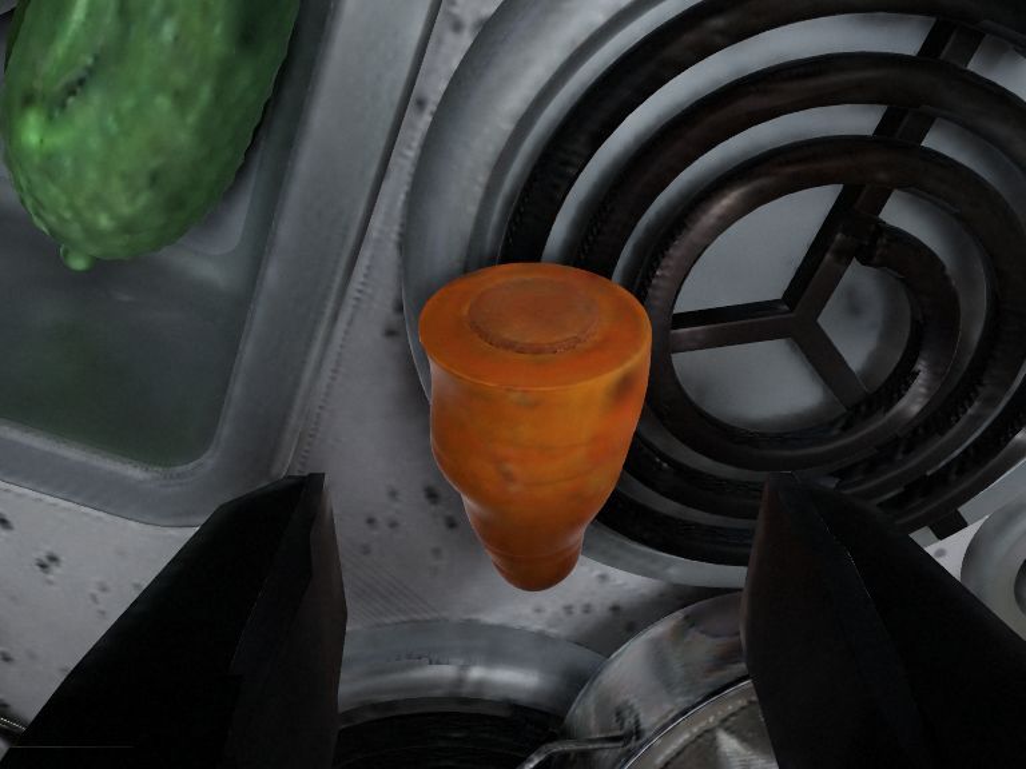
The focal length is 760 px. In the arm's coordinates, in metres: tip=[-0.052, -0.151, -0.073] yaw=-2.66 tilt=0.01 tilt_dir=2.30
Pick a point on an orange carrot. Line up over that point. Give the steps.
Orange carrot: pixel (571, 370)
Where the gripper would land: (542, 493)
Error right in the image ~ 0.003 m
Error up in the image ~ 0.019 m
Image right, in the arm's axes = (cos(yaw), sin(yaw)) = (cos(-2.66), sin(-2.66)) = (-0.886, -0.463)
Image up, in the arm's axes = (-sin(yaw), cos(yaw)) = (0.463, -0.886)
Move = error right * image right + error up * image up = 0.003 * (-0.886, -0.463) + 0.019 * (0.463, -0.886) = (0.006, -0.018) m
New position = tip + move = (-0.052, -0.151) + (0.006, -0.018) = (-0.046, -0.169) m
Distance to move = sqrt(0.006**2 + (-0.018)**2) = 0.019 m
Already lined up (within 0.02 m)? 0.019 < 0.02, so yes
